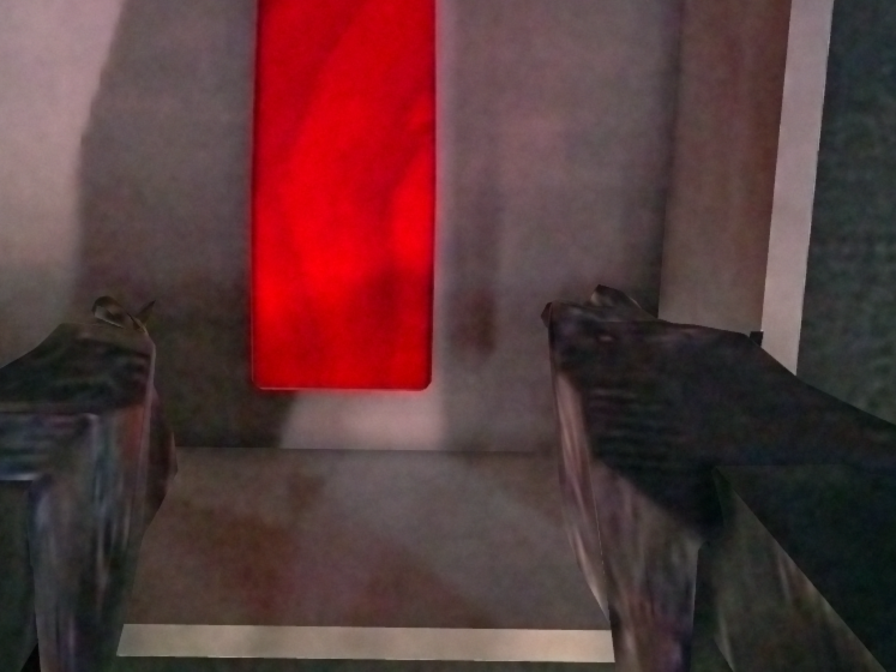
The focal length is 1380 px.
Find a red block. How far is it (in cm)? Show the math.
Location: (323, 136)
Edges: (254, 73), (436, 73)
Apparent size = 436 − 254 = 182 px
Real size ≈ 1.4 cm
Depth = focal length × real size / apparent size = 1380 × 1.4 / 182 = 10.6 cm
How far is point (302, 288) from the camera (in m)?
0.105
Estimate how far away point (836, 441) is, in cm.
7.1
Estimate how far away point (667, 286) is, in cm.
13.2
